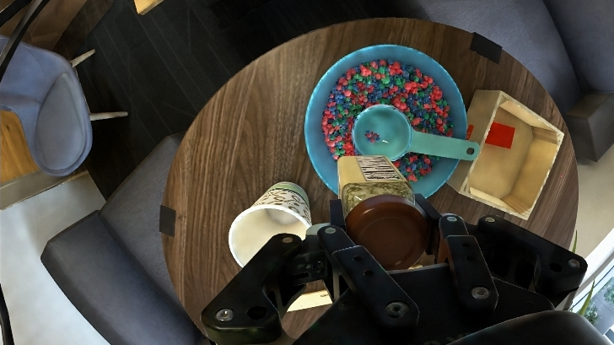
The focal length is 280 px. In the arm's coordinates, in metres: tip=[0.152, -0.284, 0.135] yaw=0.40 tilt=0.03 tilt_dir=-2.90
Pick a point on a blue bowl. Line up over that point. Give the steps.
Blue bowl: pixel (347, 61)
Where the gripper would land: (361, 177)
Offset right in the picture: about -0.004 m
Offset up in the picture: about 0.101 m
Picture right, in the arm's axes = (cos(yaw), sin(yaw)) = (cos(0.40), sin(0.40)) = (0.921, 0.389)
Picture up, in the arm's axes = (-sin(yaw), cos(yaw)) = (-0.389, 0.921)
Move = offset right * picture right + offset up * picture up = -0.004 * (0.921, 0.389) + 0.101 * (-0.389, 0.921) = (-0.043, 0.091) m
Goal = tip + move = (0.152, -0.284) + (-0.043, 0.091) = (0.109, -0.193) m
Length of the move = sqrt((-0.043)^2 + 0.091^2) = 0.101 m
Lined up to begin with (within 0.02 m)? 0.101 >= 0.02, so no
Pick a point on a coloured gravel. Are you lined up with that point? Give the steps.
Coloured gravel: pixel (395, 97)
Where the gripper would land: (361, 177)
Offset right in the picture: about 0.048 m
Offset up in the picture: about 0.063 m
Picture right, in the arm's axes = (cos(yaw), sin(yaw)) = (cos(0.40), sin(0.40)) = (0.921, 0.389)
Picture up, in the arm's axes = (-sin(yaw), cos(yaw)) = (-0.389, 0.921)
Move = offset right * picture right + offset up * picture up = 0.048 * (0.921, 0.389) + 0.063 * (-0.389, 0.921) = (0.020, 0.077) m
Goal = tip + move = (0.152, -0.284) + (0.020, 0.077) = (0.172, -0.207) m
Length of the move = sqrt(0.020^2 + 0.077^2) = 0.080 m
Lined up (within 0.02 m)? 0.080 >= 0.02, so no
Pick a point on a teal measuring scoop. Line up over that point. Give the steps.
Teal measuring scoop: pixel (374, 136)
Where the gripper would land: (361, 177)
Offset right in the picture: about 0.025 m
Offset up in the picture: about 0.020 m
Picture right, in the arm's axes = (cos(yaw), sin(yaw)) = (cos(0.40), sin(0.40)) = (0.921, 0.389)
Picture up, in the arm's axes = (-sin(yaw), cos(yaw)) = (-0.389, 0.921)
Move = offset right * picture right + offset up * picture up = 0.025 * (0.921, 0.389) + 0.020 * (-0.389, 0.921) = (0.015, 0.028) m
Goal = tip + move = (0.152, -0.284) + (0.015, 0.028) = (0.167, -0.256) m
Length of the move = sqrt(0.015^2 + 0.028^2) = 0.032 m
Lined up to begin with (within 0.02 m)? 0.032 >= 0.02, so no
